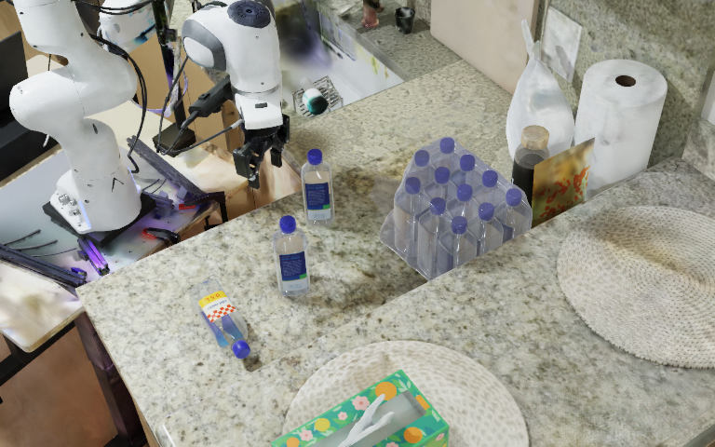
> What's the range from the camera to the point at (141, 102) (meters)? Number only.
3.33
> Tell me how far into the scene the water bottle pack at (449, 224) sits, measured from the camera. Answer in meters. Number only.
1.58
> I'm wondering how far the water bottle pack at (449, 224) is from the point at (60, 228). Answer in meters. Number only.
0.98
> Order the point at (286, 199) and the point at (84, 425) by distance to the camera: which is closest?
point at (286, 199)
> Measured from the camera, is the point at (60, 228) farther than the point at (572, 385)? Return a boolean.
True
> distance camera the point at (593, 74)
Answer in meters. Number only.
1.73
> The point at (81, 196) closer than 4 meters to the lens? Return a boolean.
True
